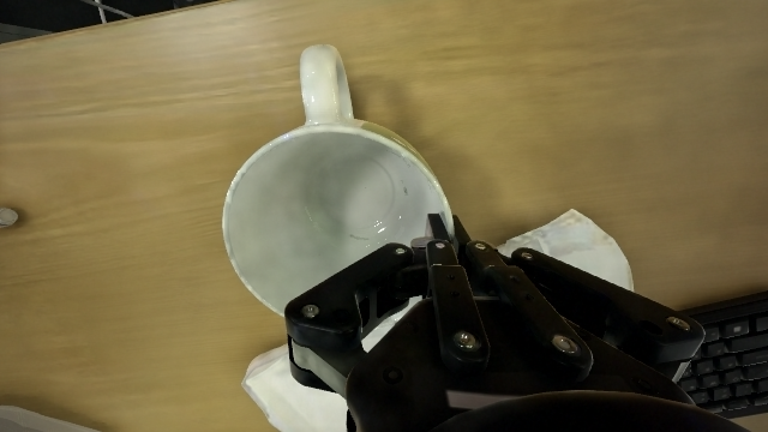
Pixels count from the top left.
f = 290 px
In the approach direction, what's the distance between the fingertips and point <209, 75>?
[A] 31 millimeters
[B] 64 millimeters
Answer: B
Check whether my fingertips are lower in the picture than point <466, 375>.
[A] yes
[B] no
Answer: B
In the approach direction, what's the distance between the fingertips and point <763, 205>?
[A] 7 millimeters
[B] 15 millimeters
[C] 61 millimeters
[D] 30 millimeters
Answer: C
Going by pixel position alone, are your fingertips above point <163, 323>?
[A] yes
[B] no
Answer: A
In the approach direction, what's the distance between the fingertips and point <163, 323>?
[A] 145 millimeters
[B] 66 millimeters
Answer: B
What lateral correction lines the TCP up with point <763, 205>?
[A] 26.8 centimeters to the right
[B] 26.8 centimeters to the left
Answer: A
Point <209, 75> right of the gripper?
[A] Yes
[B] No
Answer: B
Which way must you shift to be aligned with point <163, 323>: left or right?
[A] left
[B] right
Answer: A
